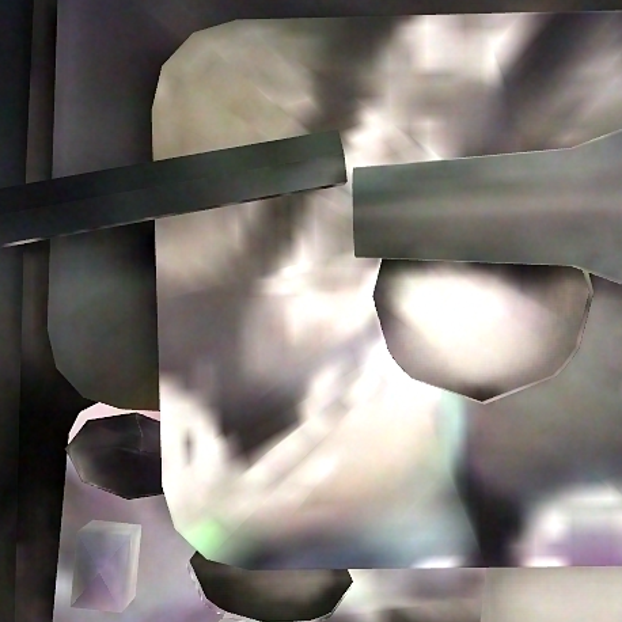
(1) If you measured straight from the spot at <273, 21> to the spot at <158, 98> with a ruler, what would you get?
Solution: 0.4 inches
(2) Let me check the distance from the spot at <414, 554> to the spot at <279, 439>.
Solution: 0.5 inches
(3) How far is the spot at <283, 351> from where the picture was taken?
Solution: 2.6 inches
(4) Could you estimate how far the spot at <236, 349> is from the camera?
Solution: 2.6 inches
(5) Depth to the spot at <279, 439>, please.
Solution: 2.6 inches
